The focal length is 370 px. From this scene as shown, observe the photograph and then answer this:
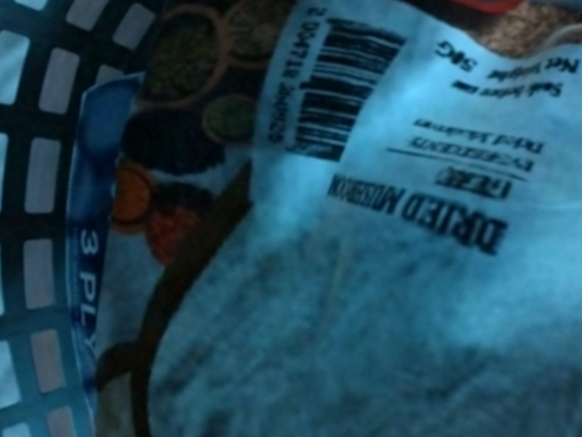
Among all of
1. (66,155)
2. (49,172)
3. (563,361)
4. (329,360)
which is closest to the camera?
(563,361)

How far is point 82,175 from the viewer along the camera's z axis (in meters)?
0.100

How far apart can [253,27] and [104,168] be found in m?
0.060

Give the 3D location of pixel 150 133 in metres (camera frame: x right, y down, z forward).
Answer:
(-0.026, -0.015, 0.065)

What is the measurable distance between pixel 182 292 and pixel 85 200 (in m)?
0.057

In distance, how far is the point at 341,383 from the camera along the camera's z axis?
5.3 centimetres

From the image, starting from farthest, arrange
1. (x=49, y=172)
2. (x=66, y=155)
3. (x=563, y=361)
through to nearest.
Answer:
(x=49, y=172) > (x=66, y=155) > (x=563, y=361)

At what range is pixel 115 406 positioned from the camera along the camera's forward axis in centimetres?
6.7

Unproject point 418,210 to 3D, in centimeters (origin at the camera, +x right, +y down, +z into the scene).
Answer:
(1.5, -0.1, 4.2)

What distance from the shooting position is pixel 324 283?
55 millimetres

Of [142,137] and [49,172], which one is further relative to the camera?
[49,172]

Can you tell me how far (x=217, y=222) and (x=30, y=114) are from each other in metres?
0.098

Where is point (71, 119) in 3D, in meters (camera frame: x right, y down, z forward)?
(-0.084, -0.037, 0.122)

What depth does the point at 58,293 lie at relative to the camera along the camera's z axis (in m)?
0.128

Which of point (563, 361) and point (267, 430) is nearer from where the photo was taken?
point (563, 361)

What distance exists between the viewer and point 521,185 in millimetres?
37

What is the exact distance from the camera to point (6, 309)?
0.107 meters

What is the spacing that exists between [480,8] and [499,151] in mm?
30

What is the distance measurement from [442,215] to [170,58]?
0.181 ft

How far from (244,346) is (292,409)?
0.013 metres

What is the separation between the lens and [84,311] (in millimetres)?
97

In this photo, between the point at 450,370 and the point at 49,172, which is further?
the point at 49,172

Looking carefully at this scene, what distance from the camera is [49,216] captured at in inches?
4.79
